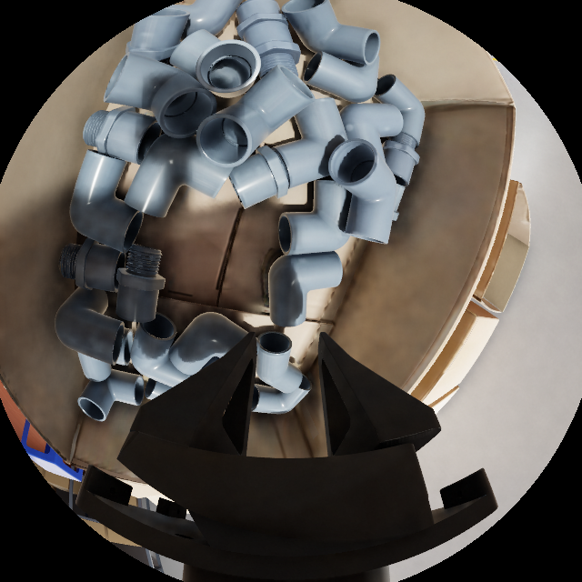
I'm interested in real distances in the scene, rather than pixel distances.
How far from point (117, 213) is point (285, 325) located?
120 millimetres

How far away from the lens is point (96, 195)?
0.066 m

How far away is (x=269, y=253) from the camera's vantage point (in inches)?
5.55

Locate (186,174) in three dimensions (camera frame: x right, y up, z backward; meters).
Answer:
(-0.049, 0.055, -0.082)

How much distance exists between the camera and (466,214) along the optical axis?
0.089 meters

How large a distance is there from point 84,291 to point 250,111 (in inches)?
5.22

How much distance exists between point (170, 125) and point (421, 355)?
0.581 ft

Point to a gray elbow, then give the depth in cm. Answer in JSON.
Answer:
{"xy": [322, 274], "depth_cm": 13.1}

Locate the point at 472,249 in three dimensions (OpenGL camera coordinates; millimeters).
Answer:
(99, 23, -86)

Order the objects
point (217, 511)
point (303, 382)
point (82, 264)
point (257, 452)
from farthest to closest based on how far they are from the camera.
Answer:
point (303, 382), point (257, 452), point (82, 264), point (217, 511)

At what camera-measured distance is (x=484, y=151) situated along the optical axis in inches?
2.84

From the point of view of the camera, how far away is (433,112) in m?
0.103

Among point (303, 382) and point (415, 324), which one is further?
point (303, 382)

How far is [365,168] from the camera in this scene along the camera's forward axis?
0.104 meters

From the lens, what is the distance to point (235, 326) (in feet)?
0.444

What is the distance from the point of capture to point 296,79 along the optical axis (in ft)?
0.226

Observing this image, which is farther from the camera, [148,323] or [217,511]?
[148,323]

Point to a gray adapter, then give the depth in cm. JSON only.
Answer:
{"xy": [265, 169], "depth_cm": 9.2}

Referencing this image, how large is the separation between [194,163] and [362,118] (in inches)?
3.80
